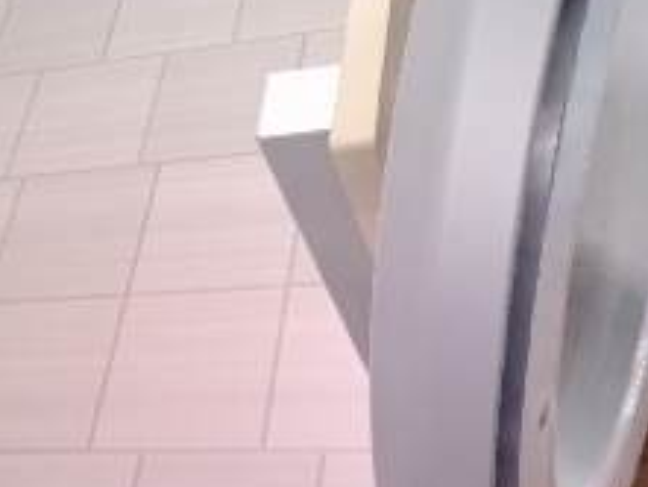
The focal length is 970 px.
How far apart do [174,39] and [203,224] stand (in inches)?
20.75

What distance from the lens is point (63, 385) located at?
1647mm

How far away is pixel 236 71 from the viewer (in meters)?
2.001

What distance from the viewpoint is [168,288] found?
1712 millimetres

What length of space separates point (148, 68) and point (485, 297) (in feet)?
6.610

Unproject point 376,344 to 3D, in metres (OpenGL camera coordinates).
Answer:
(0.009, -0.017, -0.160)

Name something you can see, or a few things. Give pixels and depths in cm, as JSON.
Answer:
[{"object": "washing machine door", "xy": [532, 324], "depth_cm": 15.5}]

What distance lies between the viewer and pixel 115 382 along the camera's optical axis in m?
1.621

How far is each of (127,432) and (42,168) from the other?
2.237ft

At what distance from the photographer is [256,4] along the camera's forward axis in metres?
2.108

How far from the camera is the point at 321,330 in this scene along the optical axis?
157.3 cm

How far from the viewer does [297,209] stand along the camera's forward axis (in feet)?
0.762

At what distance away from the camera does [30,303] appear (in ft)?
5.844

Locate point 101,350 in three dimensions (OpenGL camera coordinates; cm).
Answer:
(-39.0, -18.8, -167.1)

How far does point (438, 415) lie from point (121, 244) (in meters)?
1.703
